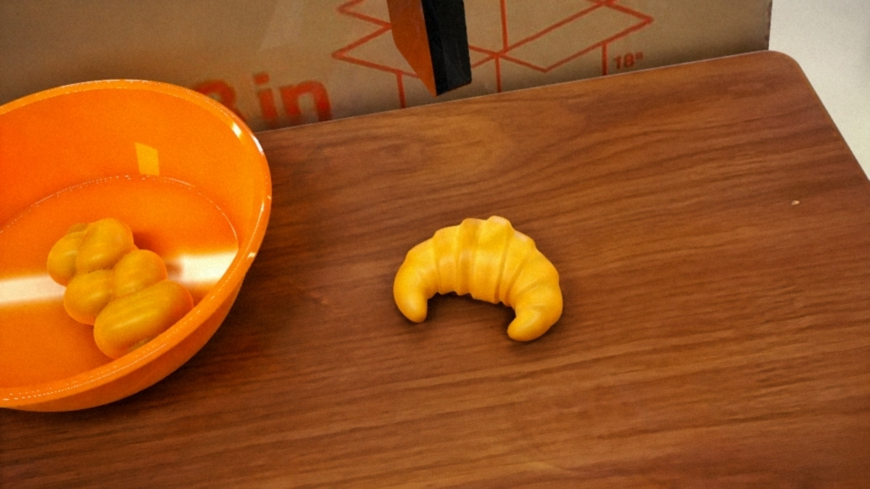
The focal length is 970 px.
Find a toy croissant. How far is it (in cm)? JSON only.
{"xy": [494, 251], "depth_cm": 36.9}
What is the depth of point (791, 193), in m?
0.405
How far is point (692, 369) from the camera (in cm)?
35.6
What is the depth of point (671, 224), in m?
0.400
